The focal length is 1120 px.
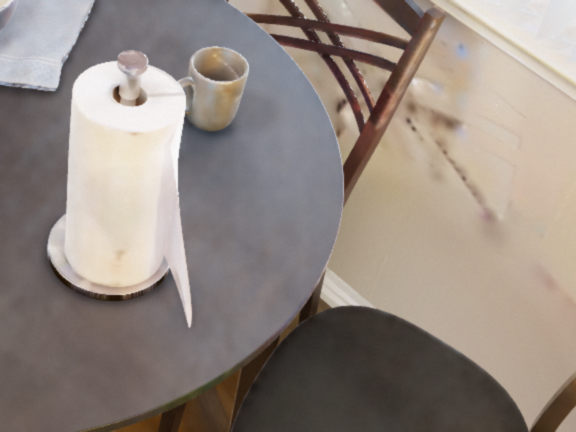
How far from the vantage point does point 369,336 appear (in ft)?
6.118

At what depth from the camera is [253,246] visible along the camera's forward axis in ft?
5.137

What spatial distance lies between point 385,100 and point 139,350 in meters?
0.710

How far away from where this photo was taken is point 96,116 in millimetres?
1253

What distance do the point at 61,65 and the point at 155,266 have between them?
0.454m

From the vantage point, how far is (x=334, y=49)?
79.38 inches

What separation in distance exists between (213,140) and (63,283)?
1.207 feet

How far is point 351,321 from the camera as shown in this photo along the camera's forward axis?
1884mm

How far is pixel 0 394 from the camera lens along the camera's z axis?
132.2cm

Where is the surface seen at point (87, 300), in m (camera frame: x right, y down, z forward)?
(-0.260, 0.110, 1.444)

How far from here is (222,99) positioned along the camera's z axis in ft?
5.420

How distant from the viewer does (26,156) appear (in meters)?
1.600

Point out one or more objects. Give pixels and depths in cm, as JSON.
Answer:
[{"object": "silver paper towel holder", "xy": [60, 271], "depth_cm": 144.8}, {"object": "white paper towel roll", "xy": [105, 224], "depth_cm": 135.9}, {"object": "chair", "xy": [354, 167], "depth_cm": 198.8}, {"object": "gray mug", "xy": [213, 95], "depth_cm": 164.4}]

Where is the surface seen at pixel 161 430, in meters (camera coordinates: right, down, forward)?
(-0.237, 0.402, 2.085)

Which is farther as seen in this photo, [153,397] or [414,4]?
[414,4]

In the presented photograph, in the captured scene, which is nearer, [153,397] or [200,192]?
[153,397]

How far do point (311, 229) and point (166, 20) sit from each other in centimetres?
50.4

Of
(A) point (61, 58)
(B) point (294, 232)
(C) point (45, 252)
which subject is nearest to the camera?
(C) point (45, 252)
